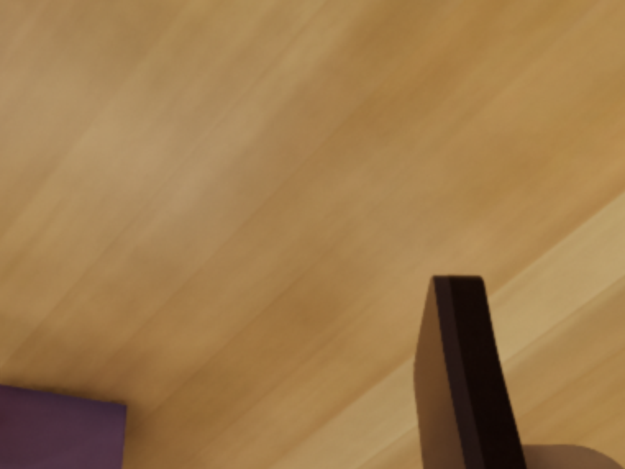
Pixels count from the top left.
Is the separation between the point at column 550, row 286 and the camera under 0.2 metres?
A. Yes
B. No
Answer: B. No
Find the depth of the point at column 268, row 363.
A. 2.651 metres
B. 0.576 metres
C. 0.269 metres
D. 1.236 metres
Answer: C. 0.269 metres
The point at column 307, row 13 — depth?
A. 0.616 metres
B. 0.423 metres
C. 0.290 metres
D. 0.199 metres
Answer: D. 0.199 metres
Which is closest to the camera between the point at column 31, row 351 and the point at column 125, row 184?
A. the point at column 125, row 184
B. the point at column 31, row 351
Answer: A. the point at column 125, row 184
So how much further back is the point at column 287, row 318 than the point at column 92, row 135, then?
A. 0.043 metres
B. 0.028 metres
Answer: A. 0.043 metres
